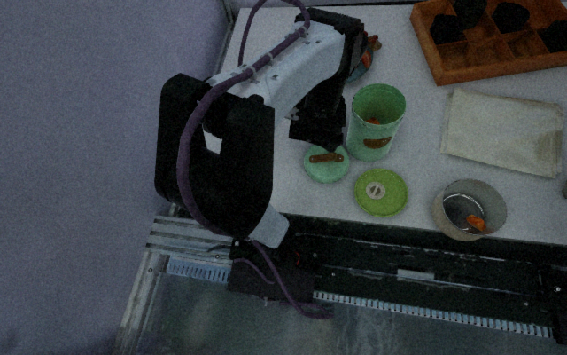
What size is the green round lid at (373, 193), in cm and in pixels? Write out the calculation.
Physical size ≈ 11.7 cm
Edge pixels: (354, 193), (408, 193)
Size in the image = 408 − 354 = 54 px
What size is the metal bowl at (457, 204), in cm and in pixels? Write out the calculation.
Physical size ≈ 11.9 cm
Edge pixels: (458, 180), (479, 238)
Size in the image = √((479 − 458)² + (238 − 180)²) = 62 px
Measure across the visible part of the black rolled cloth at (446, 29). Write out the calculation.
Physical size ≈ 7.6 cm
Edge pixels: (446, 15), (446, 43)
Size in the image = 43 − 15 = 28 px
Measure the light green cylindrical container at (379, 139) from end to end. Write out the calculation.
Physical size ≈ 18.1 cm
Edge pixels: (360, 160), (386, 83)
Size in the image = √((386 − 360)² + (160 − 83)²) = 81 px
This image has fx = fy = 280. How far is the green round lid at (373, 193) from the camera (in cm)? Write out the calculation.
Distance from the camera = focal length × physical size / size in the image = 280 × 11.7 / 54 = 60.7 cm
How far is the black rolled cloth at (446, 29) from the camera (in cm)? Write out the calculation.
Distance from the camera = focal length × physical size / size in the image = 280 × 7.6 / 28 = 76.0 cm
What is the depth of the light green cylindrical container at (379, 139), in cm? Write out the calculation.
Distance from the camera = focal length × physical size / size in the image = 280 × 18.1 / 81 = 62.6 cm
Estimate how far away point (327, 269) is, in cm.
58.5
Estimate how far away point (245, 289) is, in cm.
57.8
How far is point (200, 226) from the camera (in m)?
0.675
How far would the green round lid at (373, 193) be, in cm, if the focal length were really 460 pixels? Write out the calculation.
Distance from the camera = focal length × physical size / size in the image = 460 × 11.7 / 54 = 99.7 cm
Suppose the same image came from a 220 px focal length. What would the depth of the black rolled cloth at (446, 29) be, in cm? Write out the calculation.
Distance from the camera = focal length × physical size / size in the image = 220 × 7.6 / 28 = 59.7 cm
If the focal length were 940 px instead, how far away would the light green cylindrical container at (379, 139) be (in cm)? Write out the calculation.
Distance from the camera = focal length × physical size / size in the image = 940 × 18.1 / 81 = 210.0 cm
